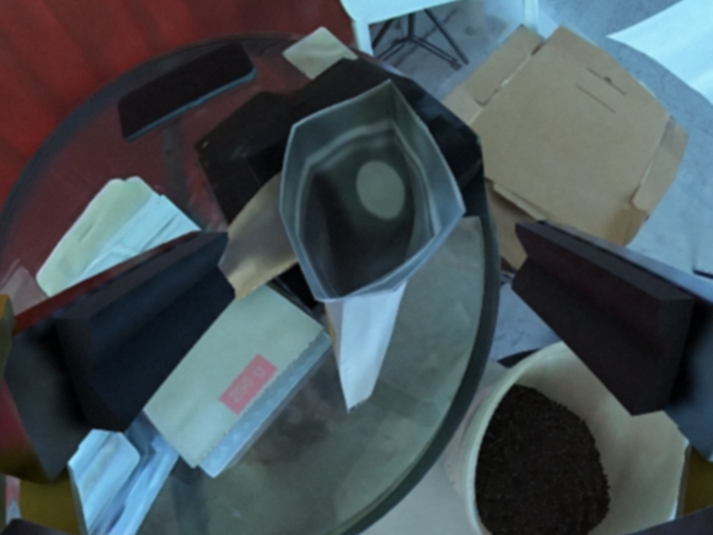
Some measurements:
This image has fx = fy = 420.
Query: Give me the depth of the open pouch at (355, 253). Use a full sentence.
Result: The open pouch at (355, 253) is at a depth of 0.220 m.
Query: Give me the depth of the black phone at (189, 81). Use a full sentence.
Result: The black phone at (189, 81) is at a depth of 0.423 m.
Query: Give me the depth of pixel (439, 165). Use a full sentence.
Result: Pixel (439, 165) is at a depth of 0.133 m.
Query: Give me the depth of pixel (699, 384). Use a full sentence.
Result: Pixel (699, 384) is at a depth of 0.046 m.
